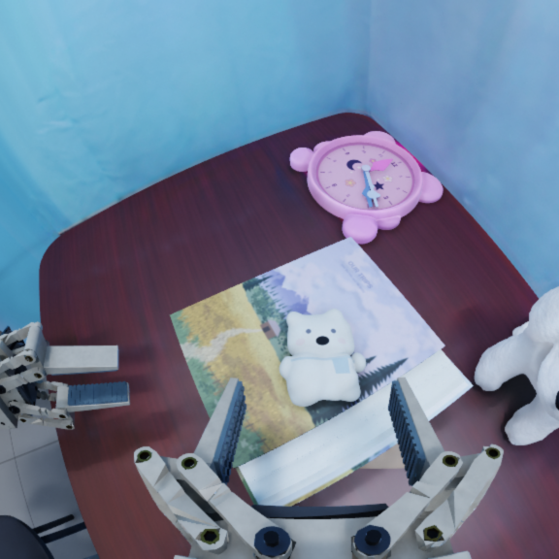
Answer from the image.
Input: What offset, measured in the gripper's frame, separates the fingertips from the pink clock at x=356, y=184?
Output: right 5.9 cm, up 9.0 cm, forward 32.0 cm
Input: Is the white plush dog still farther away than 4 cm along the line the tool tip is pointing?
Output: no
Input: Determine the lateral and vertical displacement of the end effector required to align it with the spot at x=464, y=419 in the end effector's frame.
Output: right 15.9 cm, down 13.0 cm
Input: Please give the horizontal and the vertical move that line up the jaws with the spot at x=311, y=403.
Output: left 0.4 cm, down 3.8 cm
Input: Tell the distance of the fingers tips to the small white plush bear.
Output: approximately 5.4 cm
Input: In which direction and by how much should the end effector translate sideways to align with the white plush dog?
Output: right 18.4 cm
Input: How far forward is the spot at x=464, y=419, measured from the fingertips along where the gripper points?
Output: approximately 9.4 cm
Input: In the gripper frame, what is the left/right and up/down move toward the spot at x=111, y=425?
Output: left 23.2 cm, down 14.7 cm
